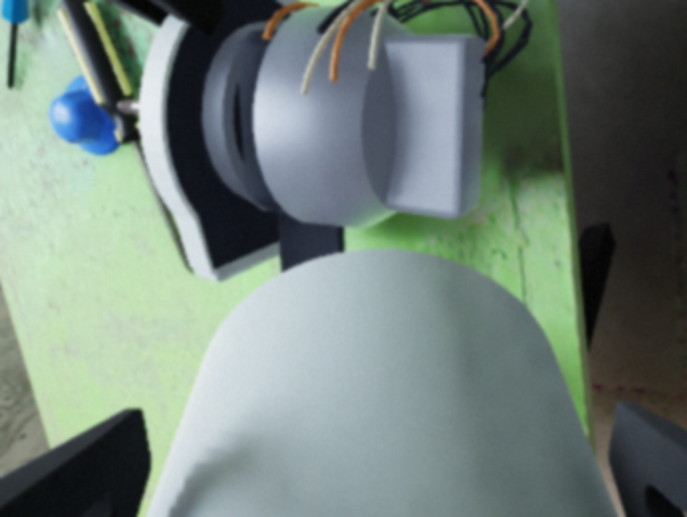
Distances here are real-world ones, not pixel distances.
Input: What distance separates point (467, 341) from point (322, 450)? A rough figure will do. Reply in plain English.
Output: Roughly 4 cm.
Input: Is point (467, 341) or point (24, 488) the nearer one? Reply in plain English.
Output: Point (24, 488) is closest.
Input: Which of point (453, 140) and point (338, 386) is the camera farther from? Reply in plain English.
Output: Point (453, 140), I'd say.
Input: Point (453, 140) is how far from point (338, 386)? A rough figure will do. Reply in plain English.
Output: About 12 cm.
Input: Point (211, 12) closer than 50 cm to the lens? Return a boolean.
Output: True
